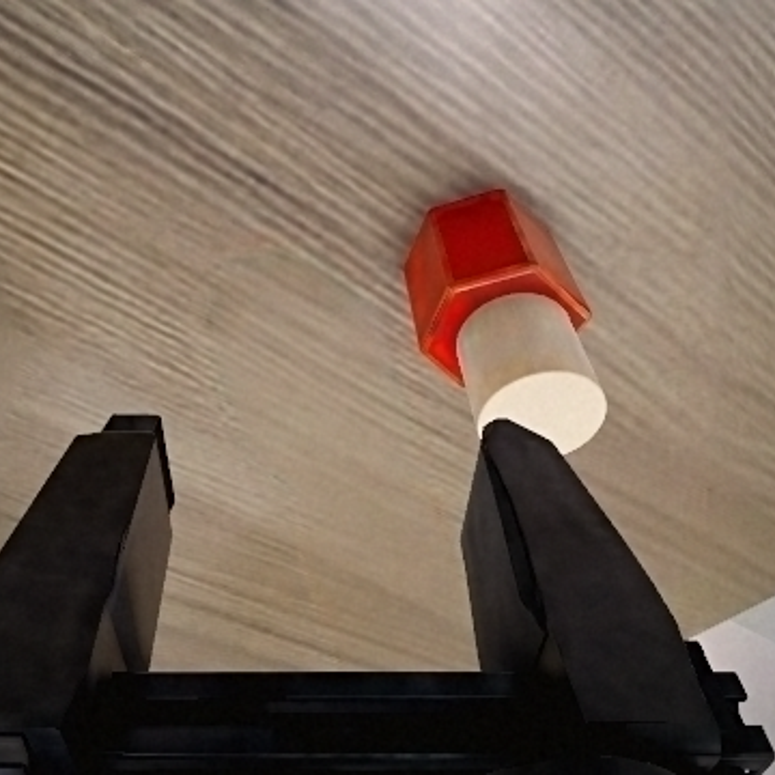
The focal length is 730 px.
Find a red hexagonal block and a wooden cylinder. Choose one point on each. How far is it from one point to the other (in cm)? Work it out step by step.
Red hexagonal block: at (451, 280), depth ≈ 18.0 cm
Wooden cylinder: at (515, 351), depth ≈ 16.4 cm
Gap across the image ≈ 2.1 cm
Depth gap = 18.0 - 16.4 = 1.6 cm
Distance = sqrt(gap across the image^2 + depth gap^2) = sqrt(2.1^2 + 1.6^2) = 2.6 cm
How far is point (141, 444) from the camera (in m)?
0.11
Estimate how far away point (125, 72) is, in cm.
18.3
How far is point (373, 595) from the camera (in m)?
0.34
